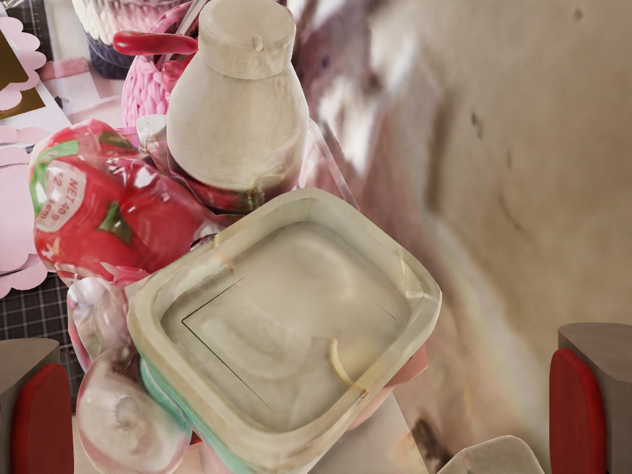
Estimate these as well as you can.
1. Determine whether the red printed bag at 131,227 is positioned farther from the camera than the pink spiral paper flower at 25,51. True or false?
False
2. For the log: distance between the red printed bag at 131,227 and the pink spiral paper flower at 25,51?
0.292 meters
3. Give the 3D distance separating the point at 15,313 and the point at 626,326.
0.340 meters
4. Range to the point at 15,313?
0.369 meters
